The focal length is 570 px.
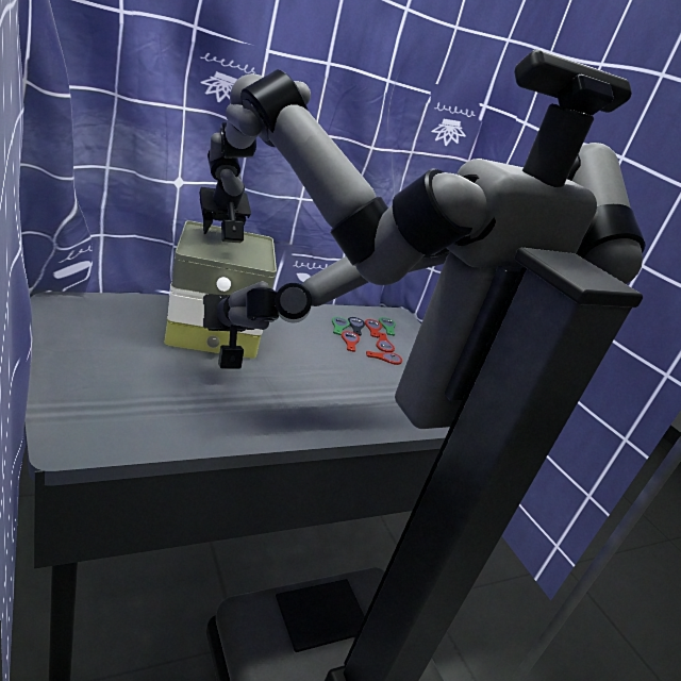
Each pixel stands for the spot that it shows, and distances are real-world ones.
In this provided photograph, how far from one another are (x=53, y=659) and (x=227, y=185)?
3.402 ft

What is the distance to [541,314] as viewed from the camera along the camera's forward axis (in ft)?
2.348

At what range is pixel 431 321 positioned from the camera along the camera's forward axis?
2.826ft

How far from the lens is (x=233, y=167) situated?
109.5 cm

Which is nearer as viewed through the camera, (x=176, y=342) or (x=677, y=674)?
(x=176, y=342)

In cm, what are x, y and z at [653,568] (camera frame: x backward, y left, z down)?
(-212.9, -117.6, 85.7)

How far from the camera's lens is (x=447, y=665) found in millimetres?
1568

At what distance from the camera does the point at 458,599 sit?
974 mm

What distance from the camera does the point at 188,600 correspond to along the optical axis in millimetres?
1534

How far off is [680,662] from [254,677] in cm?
141.3

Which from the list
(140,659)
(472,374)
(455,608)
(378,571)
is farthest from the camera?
(378,571)

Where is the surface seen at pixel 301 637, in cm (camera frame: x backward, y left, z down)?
(-129.9, 8.9, 68.1)

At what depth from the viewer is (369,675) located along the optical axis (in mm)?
1078

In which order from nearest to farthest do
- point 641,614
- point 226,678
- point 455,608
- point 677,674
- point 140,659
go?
point 455,608 → point 226,678 → point 140,659 → point 677,674 → point 641,614

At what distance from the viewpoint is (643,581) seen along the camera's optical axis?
6.742 ft

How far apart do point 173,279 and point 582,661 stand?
1611 mm

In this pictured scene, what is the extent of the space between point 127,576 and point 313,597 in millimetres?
537

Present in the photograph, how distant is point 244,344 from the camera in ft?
4.078

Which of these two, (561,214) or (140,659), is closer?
(561,214)

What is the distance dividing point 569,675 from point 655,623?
0.470 metres

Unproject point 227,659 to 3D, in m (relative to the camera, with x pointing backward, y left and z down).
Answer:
(-1.260, 0.252, 0.708)

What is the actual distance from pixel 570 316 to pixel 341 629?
1.013 metres

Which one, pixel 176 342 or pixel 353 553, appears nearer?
pixel 176 342
